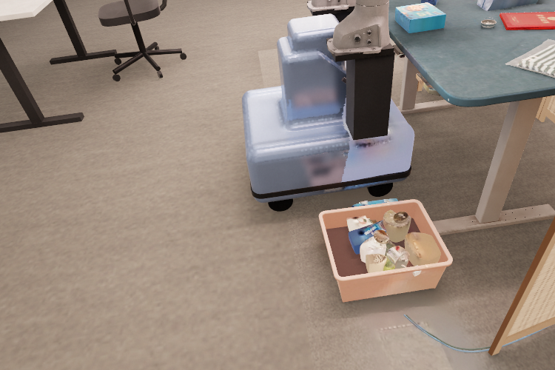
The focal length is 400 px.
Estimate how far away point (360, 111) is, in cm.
154.1
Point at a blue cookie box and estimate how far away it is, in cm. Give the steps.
Pixel: (408, 16)
Endpoints: (396, 21), (445, 13)
Span in pixels = √((445 − 396)² + (21 − 13)²) = 50 px
Physical span ≈ 18.7 cm
Depth = focal length × physical span ÷ span in pixels = 400 × 18.7 ÷ 50 = 149.6 cm
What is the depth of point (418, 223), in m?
1.637
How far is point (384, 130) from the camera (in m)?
1.609
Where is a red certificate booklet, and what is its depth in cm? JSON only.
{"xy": [522, 20], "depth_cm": 146.7}
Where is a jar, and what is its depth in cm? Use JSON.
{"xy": [398, 228], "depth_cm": 153.2}
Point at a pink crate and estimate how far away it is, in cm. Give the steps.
Pixel: (408, 278)
Endpoints: (329, 257), (442, 240)
Span in pixels = √((442 − 329)² + (257 − 240)²) = 114 px
Physical span ≈ 41.9 cm
Depth = focal length × physical span ÷ span in pixels = 400 × 41.9 ÷ 114 = 147.0 cm
